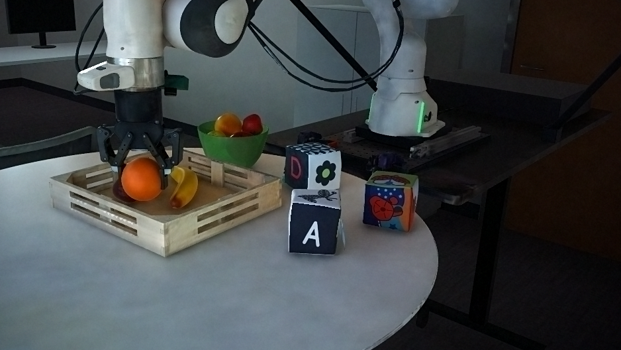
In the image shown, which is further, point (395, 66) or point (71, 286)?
point (395, 66)

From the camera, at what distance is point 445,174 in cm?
141.1

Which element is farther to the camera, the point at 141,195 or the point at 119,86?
the point at 141,195

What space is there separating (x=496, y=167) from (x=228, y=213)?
0.754 meters

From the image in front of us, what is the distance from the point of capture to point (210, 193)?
1.160 meters

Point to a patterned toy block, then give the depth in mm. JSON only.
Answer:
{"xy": [320, 172], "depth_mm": 1179}

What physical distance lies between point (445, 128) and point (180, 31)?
0.861 meters

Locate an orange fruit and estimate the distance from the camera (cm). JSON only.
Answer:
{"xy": [138, 181], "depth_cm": 99.6}

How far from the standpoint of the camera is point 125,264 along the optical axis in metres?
0.884

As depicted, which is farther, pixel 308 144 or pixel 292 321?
pixel 308 144

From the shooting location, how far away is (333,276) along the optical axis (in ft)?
2.887

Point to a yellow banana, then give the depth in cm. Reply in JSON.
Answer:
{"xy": [189, 184], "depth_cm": 110.2}

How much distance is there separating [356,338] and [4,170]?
2.886 ft

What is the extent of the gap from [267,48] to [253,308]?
0.460 metres

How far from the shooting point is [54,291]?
805mm

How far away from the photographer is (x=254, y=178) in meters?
1.141

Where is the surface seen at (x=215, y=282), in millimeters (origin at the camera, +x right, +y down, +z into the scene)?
(-133, 150, 847)

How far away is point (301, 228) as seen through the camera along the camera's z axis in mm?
928

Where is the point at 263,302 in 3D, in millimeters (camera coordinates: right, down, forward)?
(-62, 168, 803)

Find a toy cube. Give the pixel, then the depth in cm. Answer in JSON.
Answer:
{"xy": [318, 227], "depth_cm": 92.6}

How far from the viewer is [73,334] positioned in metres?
0.715
